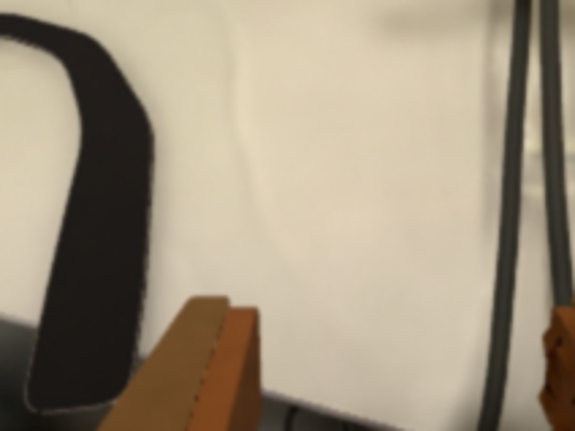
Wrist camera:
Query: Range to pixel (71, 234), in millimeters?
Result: Estimated at 200 mm.
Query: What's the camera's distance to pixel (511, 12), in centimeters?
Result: Somewhere near 21.0 cm.
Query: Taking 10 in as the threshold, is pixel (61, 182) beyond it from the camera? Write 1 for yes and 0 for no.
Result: 0
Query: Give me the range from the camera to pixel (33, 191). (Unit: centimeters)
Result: That's 20.8 cm.
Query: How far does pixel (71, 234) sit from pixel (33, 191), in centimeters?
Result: Estimated: 1.9 cm.
